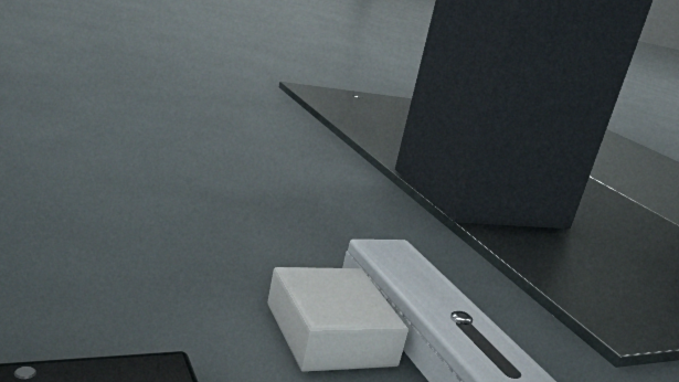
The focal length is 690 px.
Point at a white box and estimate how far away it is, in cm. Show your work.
Location: (335, 298)
Edge pixels: (276, 319), (400, 319)
Apparent size = 400 - 276 = 124 px
Real size ≈ 7.8 cm
Depth = focal length × real size / apparent size = 690 × 7.8 / 124 = 43.4 cm
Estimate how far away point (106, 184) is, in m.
0.573
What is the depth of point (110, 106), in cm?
77.3
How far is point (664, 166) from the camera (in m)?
1.135
